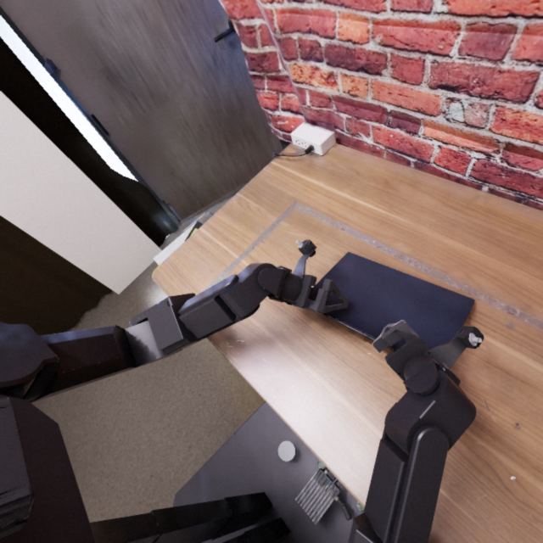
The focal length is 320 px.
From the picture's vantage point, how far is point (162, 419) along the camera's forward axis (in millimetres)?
1666

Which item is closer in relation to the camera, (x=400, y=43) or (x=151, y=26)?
(x=400, y=43)

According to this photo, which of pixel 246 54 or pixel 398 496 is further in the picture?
pixel 246 54

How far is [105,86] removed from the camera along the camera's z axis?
1.654 meters

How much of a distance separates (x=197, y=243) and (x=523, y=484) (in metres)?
0.922

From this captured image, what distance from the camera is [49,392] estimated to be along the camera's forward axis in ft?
1.454

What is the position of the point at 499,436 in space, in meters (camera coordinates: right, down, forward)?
(0.392, 0.284, 0.549)

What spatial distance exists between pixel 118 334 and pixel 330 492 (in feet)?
2.805

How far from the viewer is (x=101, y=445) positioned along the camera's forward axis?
1.691 metres

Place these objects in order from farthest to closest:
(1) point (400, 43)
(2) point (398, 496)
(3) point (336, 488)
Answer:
(3) point (336, 488), (1) point (400, 43), (2) point (398, 496)

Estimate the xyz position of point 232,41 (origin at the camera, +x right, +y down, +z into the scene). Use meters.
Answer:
(-0.212, -1.263, 1.747)

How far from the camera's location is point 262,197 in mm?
1038

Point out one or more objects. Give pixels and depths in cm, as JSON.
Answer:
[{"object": "white power outlet box", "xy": [321, 140], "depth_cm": 102.4}]

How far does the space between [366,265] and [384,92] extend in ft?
1.460

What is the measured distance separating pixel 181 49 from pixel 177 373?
1741 mm

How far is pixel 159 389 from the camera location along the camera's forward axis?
175.9 cm

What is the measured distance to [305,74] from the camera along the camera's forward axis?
950 mm

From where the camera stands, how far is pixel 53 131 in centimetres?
160.7
